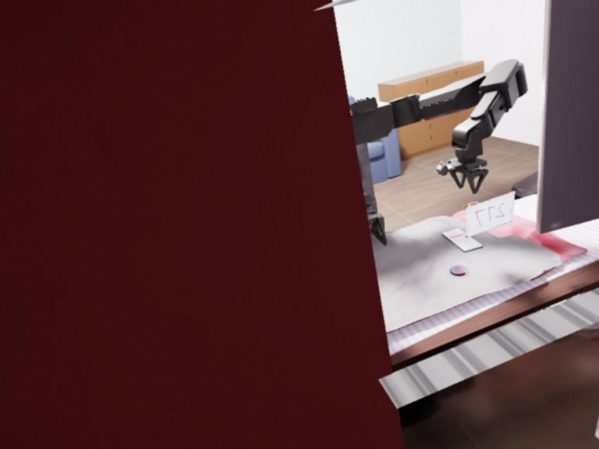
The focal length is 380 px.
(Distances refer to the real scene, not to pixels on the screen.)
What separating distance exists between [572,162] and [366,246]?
691mm

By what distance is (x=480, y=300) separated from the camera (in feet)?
3.797

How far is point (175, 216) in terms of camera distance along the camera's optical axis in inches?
27.71

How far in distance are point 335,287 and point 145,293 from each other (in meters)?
0.399

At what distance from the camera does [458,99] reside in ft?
4.399

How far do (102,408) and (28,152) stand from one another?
0.543 metres

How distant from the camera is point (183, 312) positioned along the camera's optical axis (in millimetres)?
780

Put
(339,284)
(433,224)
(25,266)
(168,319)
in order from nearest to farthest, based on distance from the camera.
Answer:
(25,266) → (168,319) → (339,284) → (433,224)

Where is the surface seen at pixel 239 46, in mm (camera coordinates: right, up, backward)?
(-98, 294, -632)

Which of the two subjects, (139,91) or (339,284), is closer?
(139,91)

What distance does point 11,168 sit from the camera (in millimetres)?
604

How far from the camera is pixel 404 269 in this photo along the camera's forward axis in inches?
52.97

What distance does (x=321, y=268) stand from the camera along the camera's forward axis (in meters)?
0.834

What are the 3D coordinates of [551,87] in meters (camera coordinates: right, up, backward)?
(0.644, 0.350, -0.979)

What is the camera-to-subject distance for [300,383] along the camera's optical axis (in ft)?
3.079

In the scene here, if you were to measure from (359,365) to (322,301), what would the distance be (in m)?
0.235

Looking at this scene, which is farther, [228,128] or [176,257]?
[176,257]
